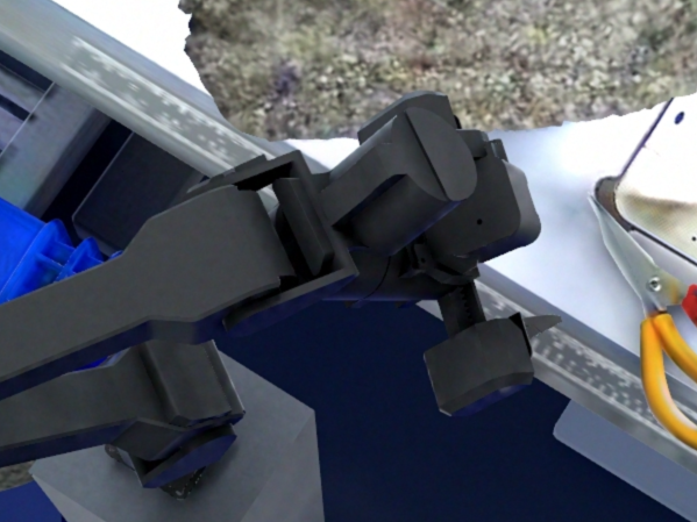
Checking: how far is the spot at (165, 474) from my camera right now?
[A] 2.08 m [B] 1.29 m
B
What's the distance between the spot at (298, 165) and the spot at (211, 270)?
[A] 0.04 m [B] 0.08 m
B
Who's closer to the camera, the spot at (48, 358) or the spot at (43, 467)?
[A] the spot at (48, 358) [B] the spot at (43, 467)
A
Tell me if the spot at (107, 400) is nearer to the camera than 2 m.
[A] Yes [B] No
A
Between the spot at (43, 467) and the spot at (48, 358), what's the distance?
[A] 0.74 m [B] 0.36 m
B
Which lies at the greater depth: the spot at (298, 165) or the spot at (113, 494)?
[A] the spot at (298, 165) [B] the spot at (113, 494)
B
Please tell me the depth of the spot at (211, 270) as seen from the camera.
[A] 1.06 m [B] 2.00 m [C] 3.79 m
A
